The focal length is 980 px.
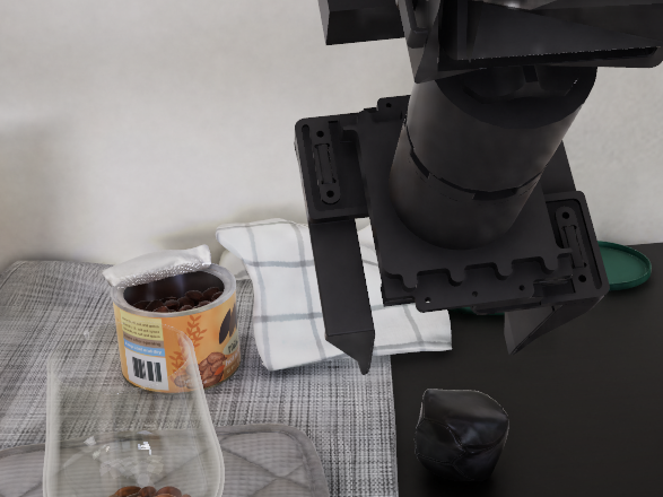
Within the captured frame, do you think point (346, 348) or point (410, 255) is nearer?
point (410, 255)

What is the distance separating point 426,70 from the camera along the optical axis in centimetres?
29.3

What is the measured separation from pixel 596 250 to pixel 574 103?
128 millimetres

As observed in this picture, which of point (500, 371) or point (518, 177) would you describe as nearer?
point (518, 177)

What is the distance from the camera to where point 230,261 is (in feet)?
2.620

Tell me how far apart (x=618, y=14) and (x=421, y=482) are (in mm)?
362

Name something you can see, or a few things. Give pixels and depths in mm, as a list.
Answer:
- clear glass (124, 403): 446 mm

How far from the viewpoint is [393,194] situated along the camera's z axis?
408 mm

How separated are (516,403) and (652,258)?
27.4 centimetres

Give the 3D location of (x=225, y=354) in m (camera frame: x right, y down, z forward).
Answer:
(-0.072, 0.072, 0.670)

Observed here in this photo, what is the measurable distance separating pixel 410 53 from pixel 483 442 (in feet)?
1.014

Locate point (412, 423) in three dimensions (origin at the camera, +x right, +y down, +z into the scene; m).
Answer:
(0.052, 0.112, 0.630)

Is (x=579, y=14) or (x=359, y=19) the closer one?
(x=579, y=14)

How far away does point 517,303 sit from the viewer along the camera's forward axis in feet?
1.374

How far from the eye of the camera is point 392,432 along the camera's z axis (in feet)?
2.025

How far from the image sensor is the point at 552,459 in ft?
1.944

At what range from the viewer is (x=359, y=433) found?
618 millimetres

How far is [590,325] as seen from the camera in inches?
29.29
